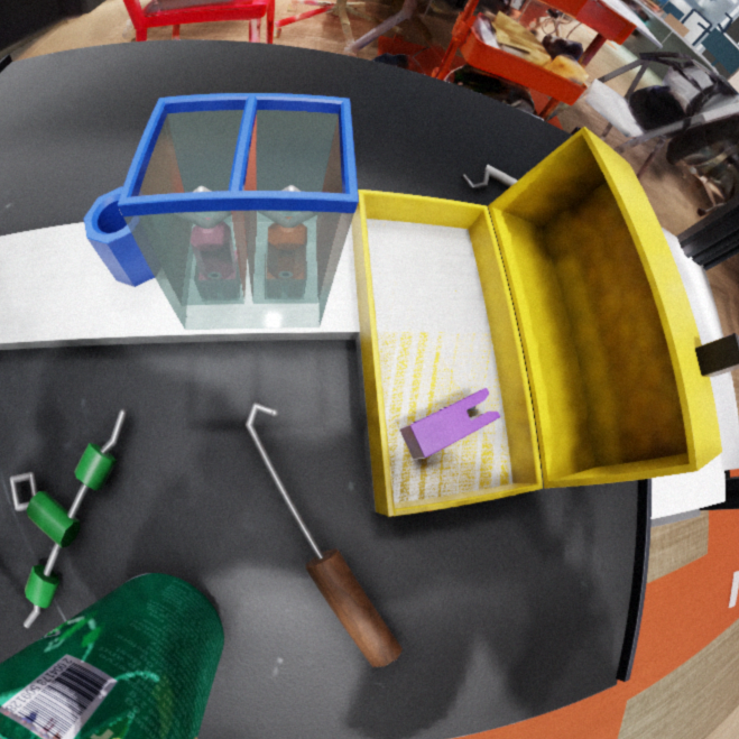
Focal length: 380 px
(1) Checking: how far is the spot at pixel <249, 352> from my camera right now?
A. 3.9 in
B. 6.8 in
Solution: B
(2) what is distance of the gaff seen at <385, 650> to the camera
A. 5.2 in
B. 2.5 in
Solution: A
(3) From where this photo was taken, how far away is the rod seen at <45, 515>?
A. 7.6 in
B. 4.5 in
Solution: B
(4) camera to the purple forked block seen at <432, 430> distance pls
A. 3.6 in
B. 6.0 in
Solution: B
(5) Is it more than 3.8 in from the camera to the spot at pixel <144, 375>?
A. Yes
B. No
Solution: A
(6) Tell me the distance between the camera and the spot at pixel <230, 536>.
A. 2.9 in
B. 5.8 in
Solution: B
(7) Report the depth value at the spot at pixel <107, 80>.
A. 4.0 in
B. 7.8 in
C. 15.1 in
D. 2.1 in
Solution: B
